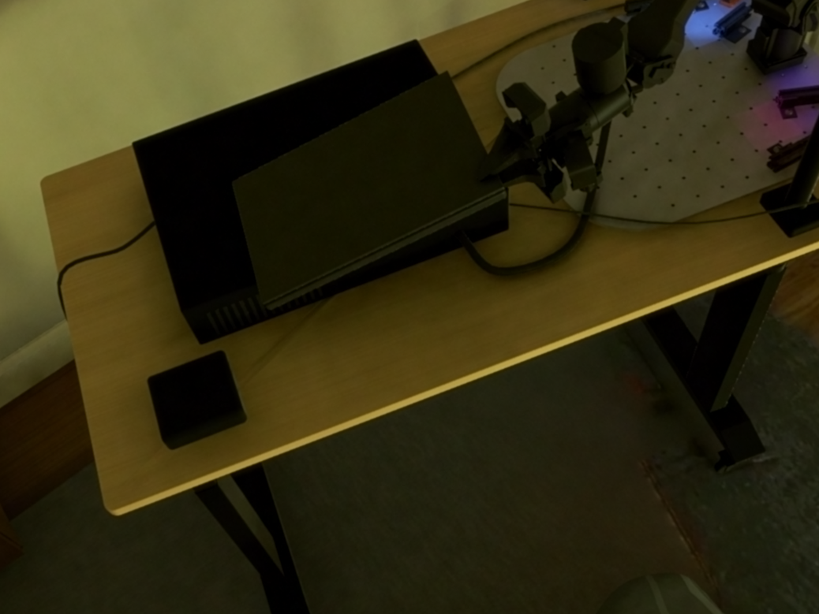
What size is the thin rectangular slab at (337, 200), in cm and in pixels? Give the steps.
True size: about 33.9 cm
Opposite edges: (247, 244), (478, 133)
Size in pixels = sqrt((478 - 247)^2 + (244 - 133)^2) = 256 px
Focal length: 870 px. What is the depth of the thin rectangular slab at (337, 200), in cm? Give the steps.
Distance from the camera = focal length * true size / size in pixels = 870 * 33.9 / 256 = 115.2 cm
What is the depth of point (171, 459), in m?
1.163
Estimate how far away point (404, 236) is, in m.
1.091
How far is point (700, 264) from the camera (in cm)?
118.7
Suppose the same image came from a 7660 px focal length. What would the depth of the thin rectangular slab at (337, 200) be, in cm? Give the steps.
Distance from the camera = focal length * true size / size in pixels = 7660 * 33.9 / 256 = 1014.4 cm
